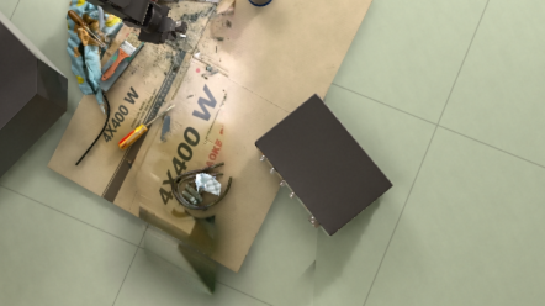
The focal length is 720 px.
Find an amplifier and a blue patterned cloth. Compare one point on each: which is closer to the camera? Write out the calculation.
Amplifier: at (339, 186), depth ≈ 176.3 cm
Blue patterned cloth: at (88, 79), depth ≈ 195.0 cm
Depths: 176.3 < 195.0
Answer: amplifier
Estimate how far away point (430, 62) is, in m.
1.896
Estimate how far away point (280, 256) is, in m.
1.867
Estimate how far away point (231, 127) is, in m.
1.912
